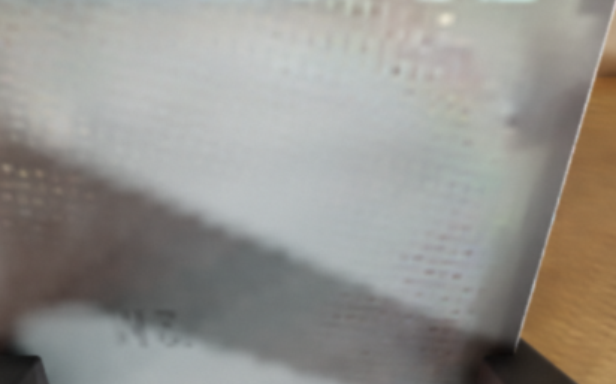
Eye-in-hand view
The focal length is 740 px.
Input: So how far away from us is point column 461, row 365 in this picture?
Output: The camera is separated from point column 461, row 365 by 7.4 cm.
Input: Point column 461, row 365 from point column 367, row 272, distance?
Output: The 3D distance between point column 461, row 365 and point column 367, row 272 comes to 1.6 cm.
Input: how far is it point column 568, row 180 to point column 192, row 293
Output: From point column 568, row 180 to point column 192, row 293 it is 24.4 cm.
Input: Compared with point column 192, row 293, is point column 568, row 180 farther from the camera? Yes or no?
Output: Yes
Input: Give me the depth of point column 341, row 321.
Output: Point column 341, row 321 has a depth from the camera of 7.0 cm.
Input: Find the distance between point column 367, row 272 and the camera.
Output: In this image, the depth of point column 367, row 272 is roughly 6.6 cm.
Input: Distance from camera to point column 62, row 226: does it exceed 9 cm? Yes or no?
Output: No
